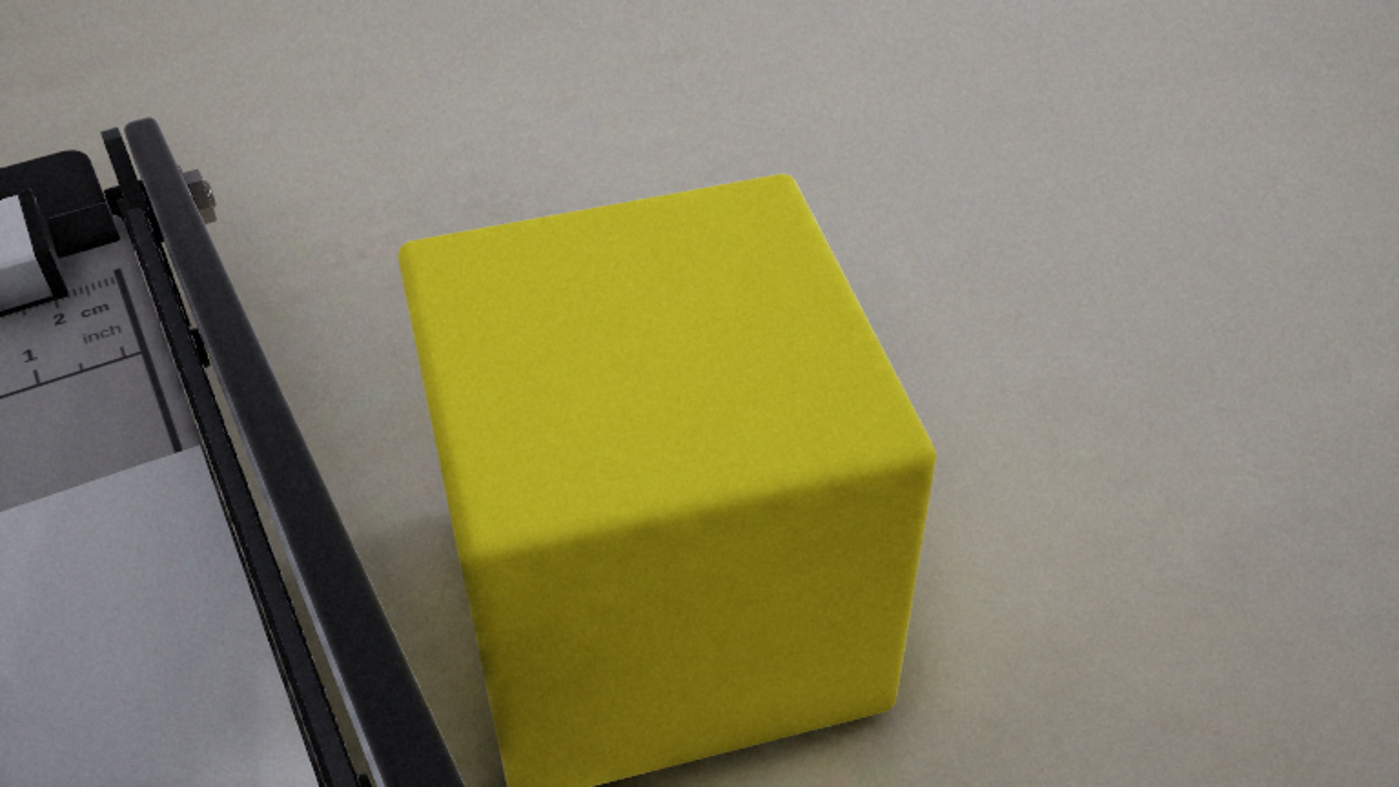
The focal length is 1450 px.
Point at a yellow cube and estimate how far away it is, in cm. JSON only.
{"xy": [765, 534], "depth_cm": 18.3}
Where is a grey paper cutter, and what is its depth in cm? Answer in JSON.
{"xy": [124, 398], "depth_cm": 21.8}
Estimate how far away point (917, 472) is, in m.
0.182
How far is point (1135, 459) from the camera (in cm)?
26.2
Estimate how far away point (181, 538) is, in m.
0.199
